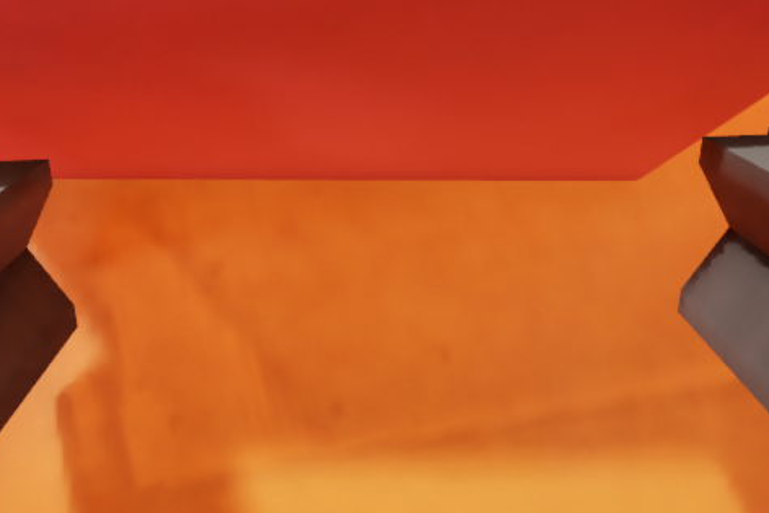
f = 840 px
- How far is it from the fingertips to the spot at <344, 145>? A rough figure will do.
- around 1 centimeter
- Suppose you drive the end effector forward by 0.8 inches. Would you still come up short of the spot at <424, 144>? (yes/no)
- no
